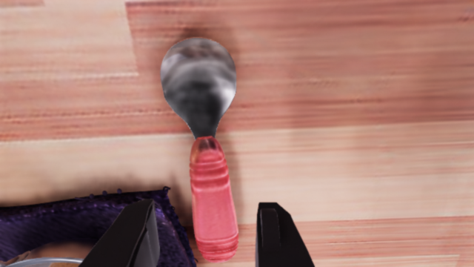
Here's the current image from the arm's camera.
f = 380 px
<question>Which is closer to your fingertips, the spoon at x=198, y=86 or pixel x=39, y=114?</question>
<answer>The spoon at x=198, y=86.</answer>
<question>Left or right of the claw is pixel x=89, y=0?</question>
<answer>Left.</answer>
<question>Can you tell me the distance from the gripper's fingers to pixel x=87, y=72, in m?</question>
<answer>0.081 m.</answer>
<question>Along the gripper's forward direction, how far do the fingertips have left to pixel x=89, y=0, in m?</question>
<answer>0.046 m.</answer>
